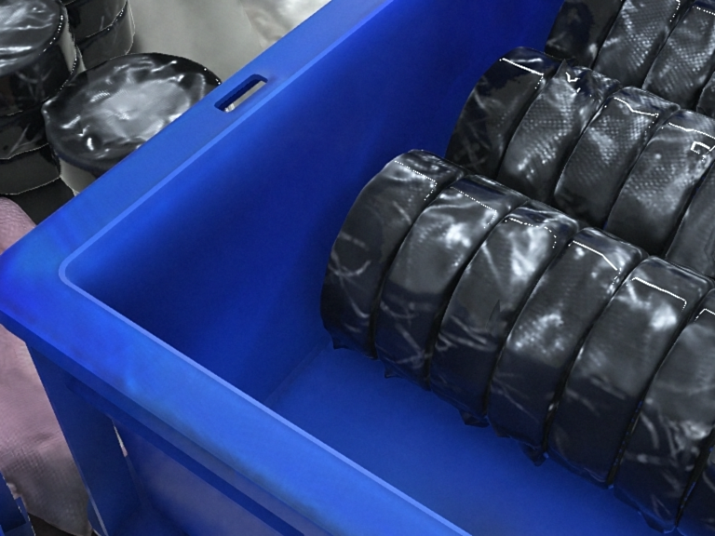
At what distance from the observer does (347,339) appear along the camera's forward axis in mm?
362

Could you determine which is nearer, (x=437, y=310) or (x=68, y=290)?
(x=68, y=290)

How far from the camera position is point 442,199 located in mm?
342

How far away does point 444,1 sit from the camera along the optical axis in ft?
1.19

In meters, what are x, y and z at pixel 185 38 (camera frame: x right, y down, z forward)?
(-0.087, -0.117, 0.536)

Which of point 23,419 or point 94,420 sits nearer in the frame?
point 94,420

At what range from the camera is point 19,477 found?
0.35 m

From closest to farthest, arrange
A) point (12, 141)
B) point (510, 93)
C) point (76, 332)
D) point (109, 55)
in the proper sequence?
1. point (76, 332)
2. point (510, 93)
3. point (12, 141)
4. point (109, 55)

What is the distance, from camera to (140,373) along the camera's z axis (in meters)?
0.24

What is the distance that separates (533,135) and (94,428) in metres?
0.18

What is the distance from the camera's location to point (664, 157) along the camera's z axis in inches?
14.04

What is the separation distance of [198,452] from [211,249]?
0.09 metres

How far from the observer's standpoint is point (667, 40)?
415 mm

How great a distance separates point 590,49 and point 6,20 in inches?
9.46

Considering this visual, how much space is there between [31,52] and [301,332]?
0.532 feet

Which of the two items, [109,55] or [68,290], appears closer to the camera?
[68,290]

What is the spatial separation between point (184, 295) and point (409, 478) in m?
0.10

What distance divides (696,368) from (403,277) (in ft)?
0.30

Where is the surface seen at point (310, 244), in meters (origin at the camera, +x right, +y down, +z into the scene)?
(-0.016, -0.008, 0.357)

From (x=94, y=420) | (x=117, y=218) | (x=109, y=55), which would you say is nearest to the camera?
(x=117, y=218)

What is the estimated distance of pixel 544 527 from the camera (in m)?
0.34

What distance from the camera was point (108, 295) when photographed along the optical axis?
27.9 cm

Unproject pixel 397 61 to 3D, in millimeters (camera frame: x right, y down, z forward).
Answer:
(14, -69, 354)
